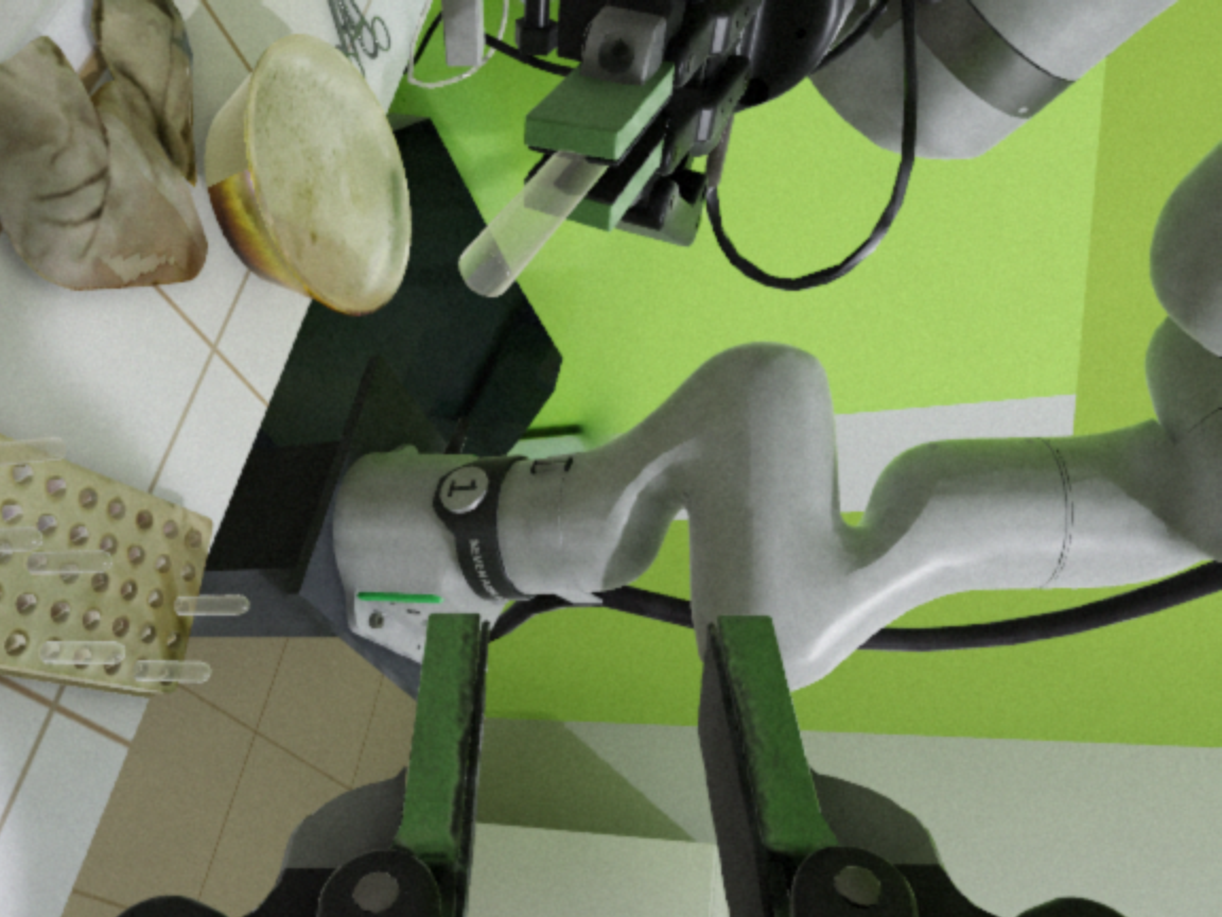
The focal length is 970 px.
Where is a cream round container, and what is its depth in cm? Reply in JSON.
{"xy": [295, 196], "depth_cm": 69.1}
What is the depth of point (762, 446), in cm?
66.9
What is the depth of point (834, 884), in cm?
9.5
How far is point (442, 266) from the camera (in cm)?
116.8
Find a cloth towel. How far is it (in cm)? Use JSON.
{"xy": [109, 223], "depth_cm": 55.9}
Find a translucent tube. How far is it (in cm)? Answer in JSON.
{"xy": [1, 457], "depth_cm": 47.0}
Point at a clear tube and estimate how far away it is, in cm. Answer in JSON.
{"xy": [544, 200], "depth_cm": 20.5}
